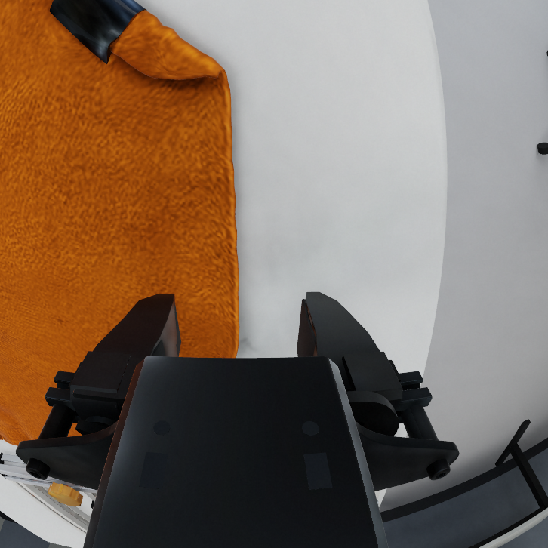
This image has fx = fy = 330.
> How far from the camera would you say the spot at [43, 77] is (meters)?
Around 0.084 m
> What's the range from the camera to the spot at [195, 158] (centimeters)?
Around 10.8 cm
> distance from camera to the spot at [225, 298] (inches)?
Around 5.4 in
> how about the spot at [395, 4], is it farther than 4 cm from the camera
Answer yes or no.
Yes
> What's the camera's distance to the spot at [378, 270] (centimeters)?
Around 14.3 cm
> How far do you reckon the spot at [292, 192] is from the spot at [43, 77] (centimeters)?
Around 10.8 cm
